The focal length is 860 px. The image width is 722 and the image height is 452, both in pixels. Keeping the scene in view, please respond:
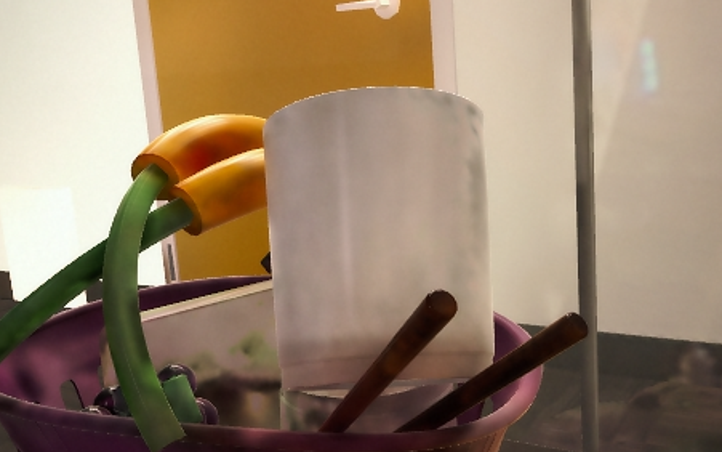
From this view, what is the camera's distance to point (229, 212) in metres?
0.271

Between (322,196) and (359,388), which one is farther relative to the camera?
(322,196)

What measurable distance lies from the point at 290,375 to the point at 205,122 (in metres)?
0.097

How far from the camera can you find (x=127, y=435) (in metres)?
0.243

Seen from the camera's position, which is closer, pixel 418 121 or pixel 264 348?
pixel 418 121

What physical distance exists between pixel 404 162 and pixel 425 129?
0.47 inches

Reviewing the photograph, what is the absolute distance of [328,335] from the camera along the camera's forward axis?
232mm

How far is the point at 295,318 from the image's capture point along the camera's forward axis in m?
0.241

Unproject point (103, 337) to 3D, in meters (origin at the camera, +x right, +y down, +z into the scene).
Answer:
(-0.093, 0.040, 0.310)

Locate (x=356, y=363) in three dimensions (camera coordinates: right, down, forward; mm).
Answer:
(-1, 36, 229)

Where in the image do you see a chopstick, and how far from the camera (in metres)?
(394, 359), 0.200 metres

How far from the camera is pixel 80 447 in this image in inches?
10.32

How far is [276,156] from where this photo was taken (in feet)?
0.833

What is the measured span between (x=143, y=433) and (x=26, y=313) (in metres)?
0.057

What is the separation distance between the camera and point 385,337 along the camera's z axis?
228 millimetres

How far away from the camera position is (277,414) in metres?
0.352

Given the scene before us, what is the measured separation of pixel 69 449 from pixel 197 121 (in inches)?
4.46
